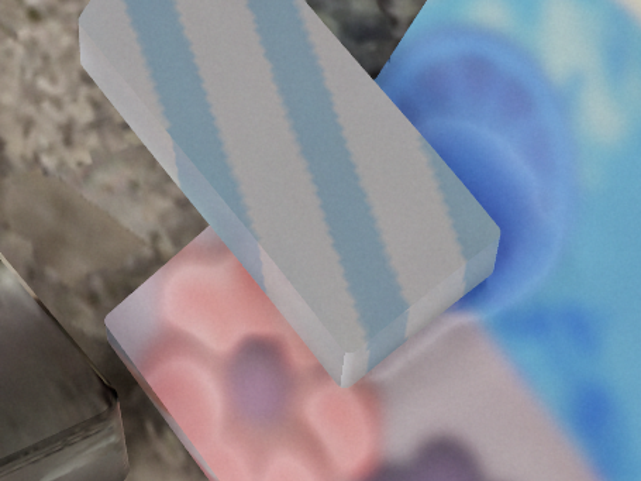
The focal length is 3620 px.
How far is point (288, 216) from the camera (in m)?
0.737
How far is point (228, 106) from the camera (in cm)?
74.6
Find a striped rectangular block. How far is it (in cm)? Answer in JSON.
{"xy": [403, 237], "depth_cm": 73.7}
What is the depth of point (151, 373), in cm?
74.4
